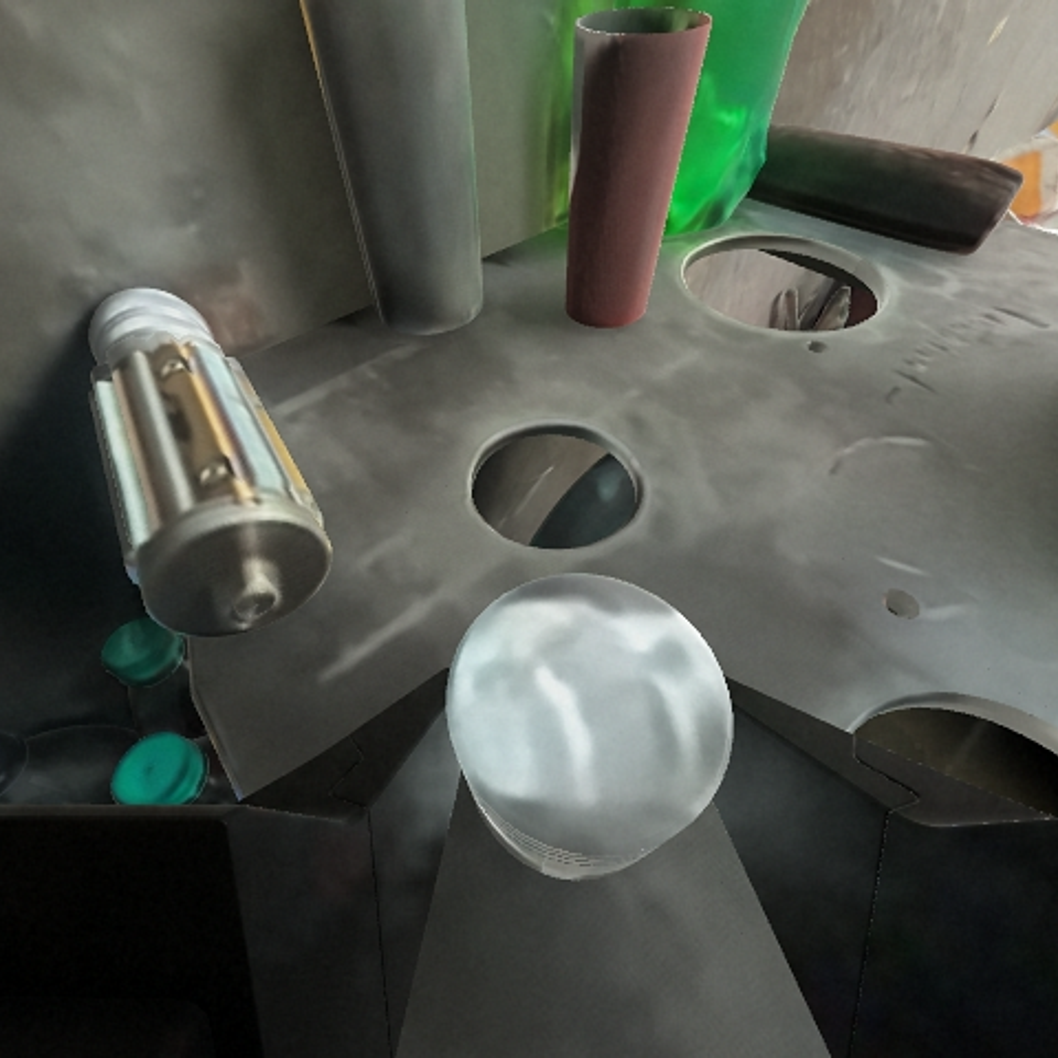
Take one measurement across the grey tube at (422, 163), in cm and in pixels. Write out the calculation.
Real size ≈ 5.1 cm
Endpoints: (341, 169), (473, 160)
Size in the image = √((473 − 341)² + (169 − 160)²) = 132 px
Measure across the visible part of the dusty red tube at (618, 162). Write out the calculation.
Real size ≈ 4.1 cm
Endpoints: (571, 152), (676, 176)
Size in the image = √((676 − 571)² + (176 − 152)²) = 108 px
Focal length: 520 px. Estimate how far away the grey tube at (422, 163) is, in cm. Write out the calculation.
Depth = focal length × real size ÷ size in the image = 520 × 5.1 ÷ 132 = 20.1 cm
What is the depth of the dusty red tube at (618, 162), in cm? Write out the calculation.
Depth = focal length × real size ÷ size in the image = 520 × 4.1 ÷ 108 = 19.7 cm
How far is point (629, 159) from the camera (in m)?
0.185
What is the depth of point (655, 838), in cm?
7.0
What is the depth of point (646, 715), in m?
0.078
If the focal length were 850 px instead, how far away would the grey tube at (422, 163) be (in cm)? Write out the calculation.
Depth = focal length × real size ÷ size in the image = 850 × 5.1 ÷ 132 = 32.8 cm
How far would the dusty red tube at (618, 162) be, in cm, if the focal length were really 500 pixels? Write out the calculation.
Depth = focal length × real size ÷ size in the image = 500 × 4.1 ÷ 108 = 19.0 cm
